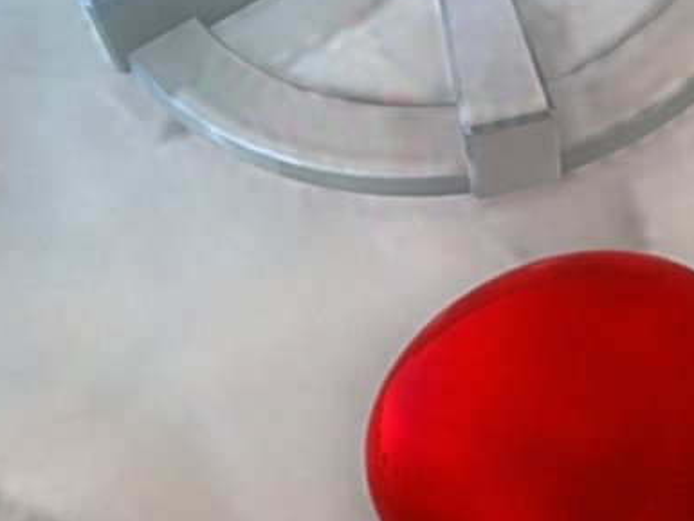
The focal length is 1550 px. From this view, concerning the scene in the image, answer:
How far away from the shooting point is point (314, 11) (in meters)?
0.275

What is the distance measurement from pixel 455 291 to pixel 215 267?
40 millimetres

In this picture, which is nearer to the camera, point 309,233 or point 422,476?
point 422,476

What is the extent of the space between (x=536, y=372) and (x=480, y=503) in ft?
0.057

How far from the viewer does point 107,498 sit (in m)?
0.238

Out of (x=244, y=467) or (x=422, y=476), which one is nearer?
(x=422, y=476)

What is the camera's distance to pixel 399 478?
0.196m

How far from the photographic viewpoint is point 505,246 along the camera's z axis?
0.814ft

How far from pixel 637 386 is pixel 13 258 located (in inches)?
4.73

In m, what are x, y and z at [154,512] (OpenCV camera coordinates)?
(-0.029, 0.038, 0.236)

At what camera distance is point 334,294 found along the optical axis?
9.79 inches

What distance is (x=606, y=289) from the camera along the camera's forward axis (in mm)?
192

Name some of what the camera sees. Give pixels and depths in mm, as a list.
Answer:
- red toy strawberry (574, 408): 184 mm

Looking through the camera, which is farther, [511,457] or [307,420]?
[307,420]

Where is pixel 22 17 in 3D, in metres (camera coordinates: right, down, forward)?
(-0.060, -0.045, 0.286)

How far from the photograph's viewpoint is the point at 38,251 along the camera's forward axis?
0.858 feet

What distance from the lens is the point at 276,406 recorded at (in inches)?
9.49

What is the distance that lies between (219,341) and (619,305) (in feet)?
0.262
